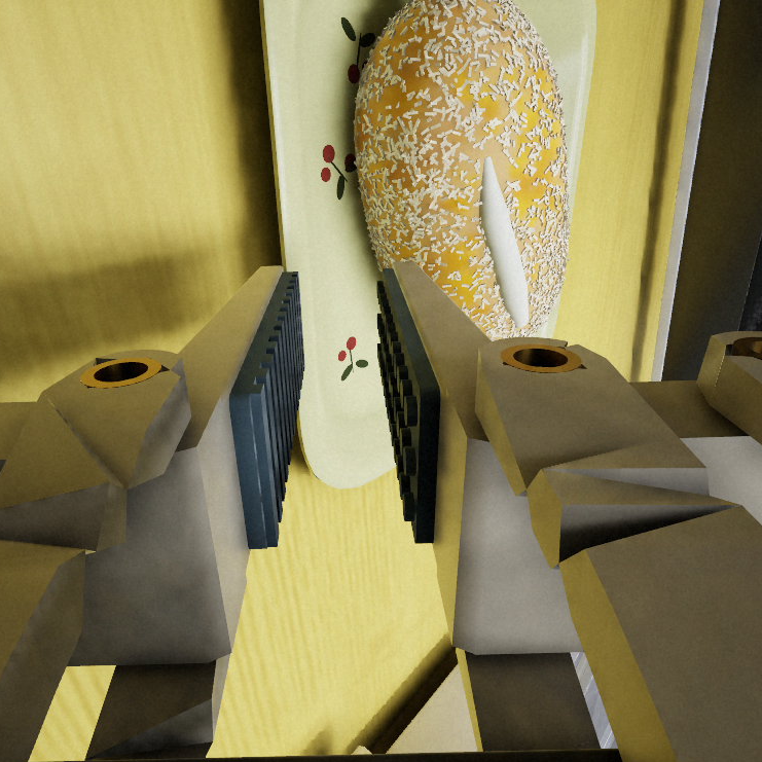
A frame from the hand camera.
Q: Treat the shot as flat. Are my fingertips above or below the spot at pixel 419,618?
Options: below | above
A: above
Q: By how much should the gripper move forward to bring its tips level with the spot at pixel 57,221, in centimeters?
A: 0.7 cm
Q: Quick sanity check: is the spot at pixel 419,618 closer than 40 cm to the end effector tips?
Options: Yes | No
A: Yes
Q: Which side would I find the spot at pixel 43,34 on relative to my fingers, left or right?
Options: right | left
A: left
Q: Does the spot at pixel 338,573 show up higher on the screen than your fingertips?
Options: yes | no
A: no
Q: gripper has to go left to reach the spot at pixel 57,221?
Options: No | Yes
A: Yes
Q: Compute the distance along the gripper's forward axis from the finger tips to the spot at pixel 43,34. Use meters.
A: 0.010 m
